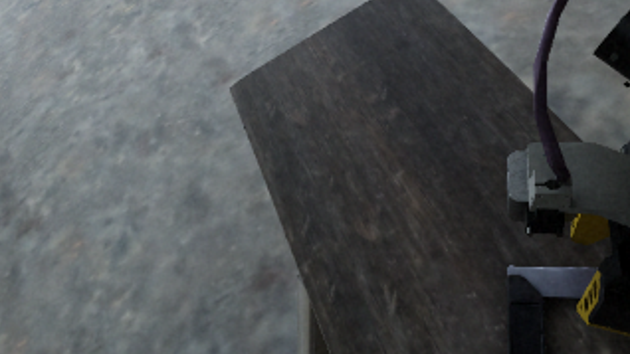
**the camera and the spot at pixel (545, 228) less than 72 cm apart?**
Yes

**Is distance camera to the spot at pixel (197, 111) smaller than 240 cm?**
Yes

**the depth at the spot at pixel (405, 36), in cm? A rough figure will do.**
71

**I need to know if the spot at pixel (123, 331) is closer than 300 cm to the camera.**
Yes

**ok so the spot at pixel (573, 248) and the spot at pixel (139, 194), which one is further away from the camera in this shot**
spot at pixel (139, 194)

